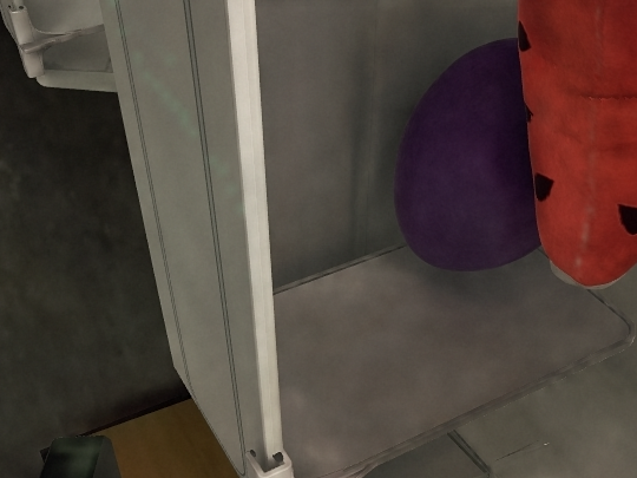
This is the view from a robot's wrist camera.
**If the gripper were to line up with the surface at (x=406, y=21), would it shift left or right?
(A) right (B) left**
A

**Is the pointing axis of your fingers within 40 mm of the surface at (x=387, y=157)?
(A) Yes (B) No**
B

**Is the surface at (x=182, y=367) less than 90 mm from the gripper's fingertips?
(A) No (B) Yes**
A

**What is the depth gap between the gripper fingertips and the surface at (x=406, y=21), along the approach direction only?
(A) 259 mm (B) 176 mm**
B

